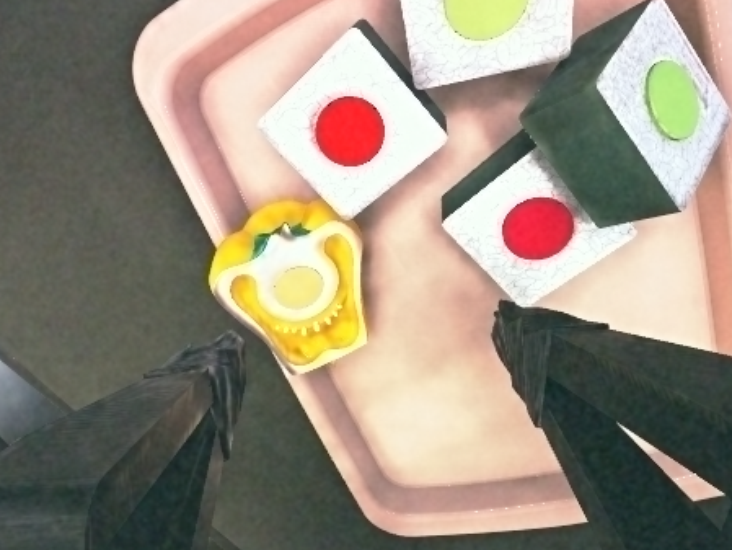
| required jaw opening for the sushi slice at (615, 100) | 4cm |
| the sushi slice at (615, 100) depth estimate | 12cm |
